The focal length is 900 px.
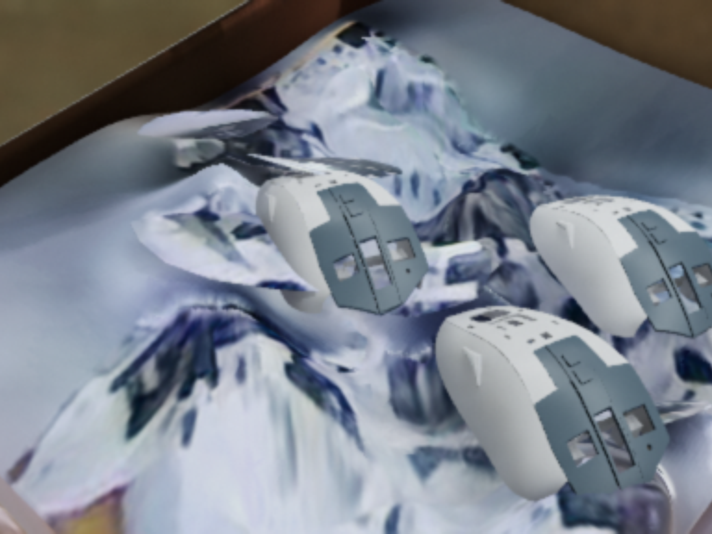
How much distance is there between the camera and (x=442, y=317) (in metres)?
0.427

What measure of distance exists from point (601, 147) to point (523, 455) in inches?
12.16

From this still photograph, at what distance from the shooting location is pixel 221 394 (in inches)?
14.86

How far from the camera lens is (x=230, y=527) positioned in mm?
356

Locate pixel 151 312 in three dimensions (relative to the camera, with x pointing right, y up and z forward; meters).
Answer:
(-0.093, -0.021, 0.410)

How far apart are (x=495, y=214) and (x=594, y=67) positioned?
18.0 cm

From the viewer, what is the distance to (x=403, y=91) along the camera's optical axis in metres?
0.609

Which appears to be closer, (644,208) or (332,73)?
(644,208)

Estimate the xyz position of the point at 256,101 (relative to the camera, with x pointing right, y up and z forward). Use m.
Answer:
(-0.065, 0.109, 0.590)

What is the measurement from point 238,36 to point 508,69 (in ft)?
0.636

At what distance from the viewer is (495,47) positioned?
0.648m

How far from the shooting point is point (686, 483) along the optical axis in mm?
404

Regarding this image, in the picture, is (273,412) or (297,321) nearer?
(273,412)

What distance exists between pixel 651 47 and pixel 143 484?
48.3cm

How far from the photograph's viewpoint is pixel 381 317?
1.439ft

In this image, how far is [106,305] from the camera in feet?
1.364

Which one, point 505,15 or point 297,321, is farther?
point 505,15
